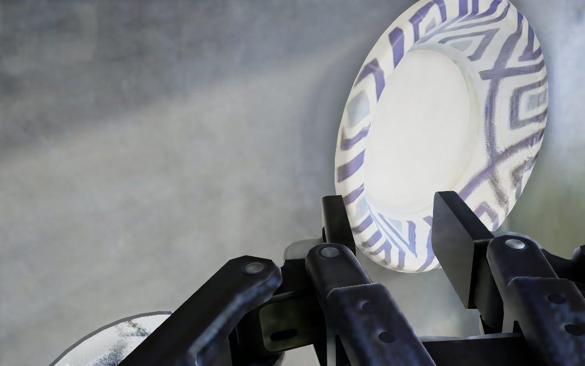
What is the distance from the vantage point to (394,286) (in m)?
0.330

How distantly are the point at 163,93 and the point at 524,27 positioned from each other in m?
0.189

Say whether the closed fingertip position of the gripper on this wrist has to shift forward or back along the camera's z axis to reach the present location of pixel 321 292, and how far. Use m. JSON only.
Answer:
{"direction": "back", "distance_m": 0.061}

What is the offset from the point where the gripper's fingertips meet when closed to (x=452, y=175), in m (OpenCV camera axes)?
(0.071, -0.017, 0.152)

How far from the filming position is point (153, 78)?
0.212 m

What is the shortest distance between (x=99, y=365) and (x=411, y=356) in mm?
200

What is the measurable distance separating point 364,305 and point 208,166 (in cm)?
15.6

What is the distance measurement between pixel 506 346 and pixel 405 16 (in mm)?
174

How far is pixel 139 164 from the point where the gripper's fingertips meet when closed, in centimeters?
11.2

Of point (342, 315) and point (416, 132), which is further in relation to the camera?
point (416, 132)

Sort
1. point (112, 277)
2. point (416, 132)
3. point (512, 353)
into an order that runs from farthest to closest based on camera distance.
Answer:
1. point (416, 132)
2. point (112, 277)
3. point (512, 353)

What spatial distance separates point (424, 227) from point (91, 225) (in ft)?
0.607

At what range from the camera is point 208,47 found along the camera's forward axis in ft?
0.721

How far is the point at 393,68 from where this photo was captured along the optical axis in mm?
229

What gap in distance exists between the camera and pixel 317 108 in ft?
0.848

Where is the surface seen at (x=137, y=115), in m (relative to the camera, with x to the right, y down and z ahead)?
(-0.065, -0.029, 0.213)

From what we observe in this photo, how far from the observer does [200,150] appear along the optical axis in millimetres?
232

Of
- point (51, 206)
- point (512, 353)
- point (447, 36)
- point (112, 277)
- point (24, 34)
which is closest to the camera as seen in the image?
point (512, 353)

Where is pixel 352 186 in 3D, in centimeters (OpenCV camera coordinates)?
(2.8, 0.2, 23.7)

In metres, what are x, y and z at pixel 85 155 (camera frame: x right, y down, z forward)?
(-0.085, -0.011, 0.207)

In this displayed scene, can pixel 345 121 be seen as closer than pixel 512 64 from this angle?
Yes

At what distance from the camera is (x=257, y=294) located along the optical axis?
109mm

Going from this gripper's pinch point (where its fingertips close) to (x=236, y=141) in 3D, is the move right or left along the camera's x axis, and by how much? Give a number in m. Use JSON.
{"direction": "left", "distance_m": 0.058}

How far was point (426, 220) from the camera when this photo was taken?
0.305 m

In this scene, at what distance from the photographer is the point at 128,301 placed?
0.236m

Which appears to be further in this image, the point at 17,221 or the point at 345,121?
the point at 345,121

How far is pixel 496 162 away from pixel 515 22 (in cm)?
8.7
